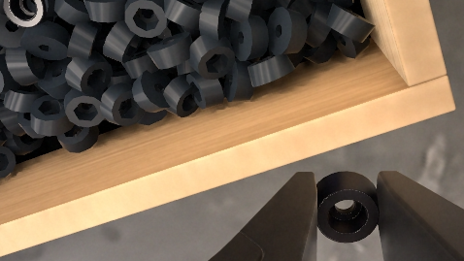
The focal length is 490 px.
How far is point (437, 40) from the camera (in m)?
0.12
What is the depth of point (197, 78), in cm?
16.9
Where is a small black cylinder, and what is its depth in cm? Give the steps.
Pixel: (334, 229)
Opposite edges: (347, 170), (349, 242)
Size in pixels = sqrt((349 - 347)**2 + (242 - 170)**2) = 72 px
Actual size ~ 1.6 cm
Distance from the camera = focal length * actual size / size in pixels = 490 * 1.6 / 72 = 10.9 cm
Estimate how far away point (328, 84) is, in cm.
15.7
